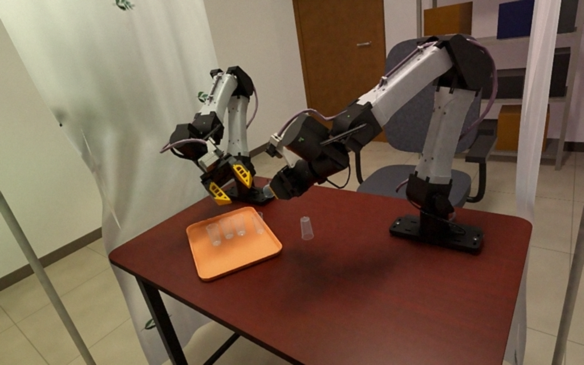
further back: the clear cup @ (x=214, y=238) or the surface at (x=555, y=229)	The surface at (x=555, y=229)
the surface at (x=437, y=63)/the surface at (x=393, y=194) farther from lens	The surface at (x=393, y=194)
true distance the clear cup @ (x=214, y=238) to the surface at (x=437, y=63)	0.668 metres
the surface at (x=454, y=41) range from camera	0.607 metres
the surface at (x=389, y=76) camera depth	0.649 metres
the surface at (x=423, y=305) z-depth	0.636 metres
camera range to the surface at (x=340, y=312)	0.653 metres
